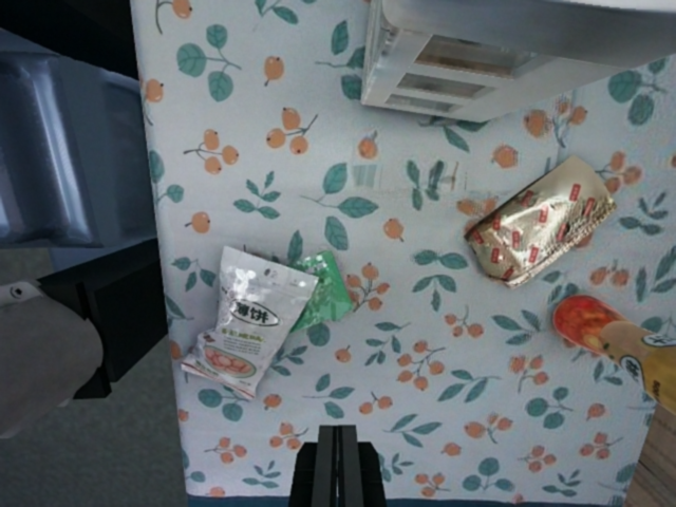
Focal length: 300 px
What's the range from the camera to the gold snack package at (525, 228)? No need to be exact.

36 cm

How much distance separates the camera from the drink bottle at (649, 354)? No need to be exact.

30 cm

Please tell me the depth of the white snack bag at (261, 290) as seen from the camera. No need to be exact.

36 cm

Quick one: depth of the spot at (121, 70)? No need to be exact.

61 cm

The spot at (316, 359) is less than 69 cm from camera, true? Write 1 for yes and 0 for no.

1

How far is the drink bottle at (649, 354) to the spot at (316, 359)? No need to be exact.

36 cm

